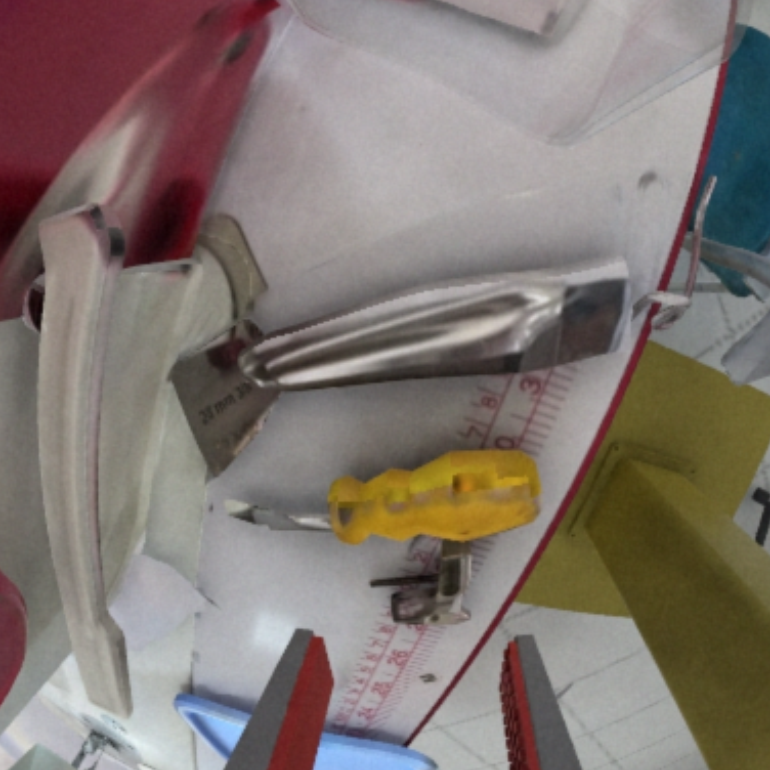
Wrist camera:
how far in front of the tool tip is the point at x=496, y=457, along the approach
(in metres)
0.026 m
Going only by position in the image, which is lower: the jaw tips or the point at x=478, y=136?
The jaw tips
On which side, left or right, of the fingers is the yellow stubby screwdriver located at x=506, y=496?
Right
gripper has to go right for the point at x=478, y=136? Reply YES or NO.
YES
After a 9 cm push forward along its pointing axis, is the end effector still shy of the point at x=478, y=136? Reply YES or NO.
NO
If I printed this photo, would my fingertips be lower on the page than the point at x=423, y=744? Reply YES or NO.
NO
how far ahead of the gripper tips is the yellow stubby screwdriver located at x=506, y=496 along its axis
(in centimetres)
1.8 cm
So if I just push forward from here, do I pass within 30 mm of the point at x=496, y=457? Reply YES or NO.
NO
